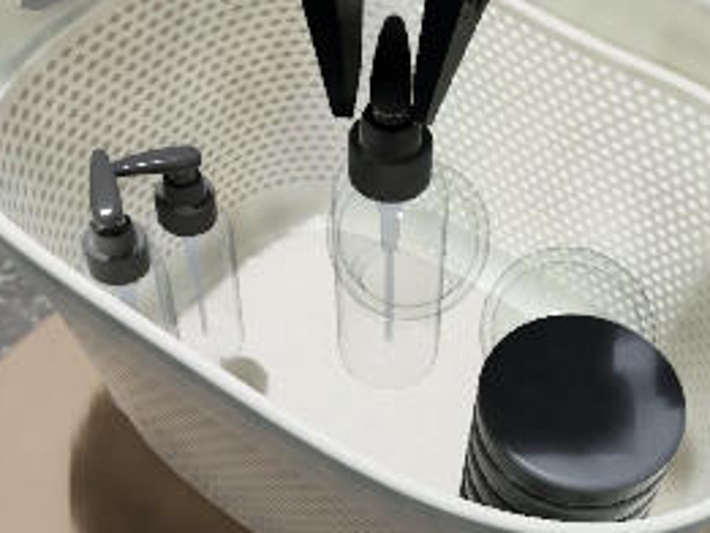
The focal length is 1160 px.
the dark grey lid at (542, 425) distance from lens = 0.41 m.
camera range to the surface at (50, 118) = 0.55 m.
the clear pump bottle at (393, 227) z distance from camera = 0.38 m.
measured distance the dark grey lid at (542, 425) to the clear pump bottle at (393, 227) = 0.09 m.
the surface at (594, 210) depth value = 0.60 m.
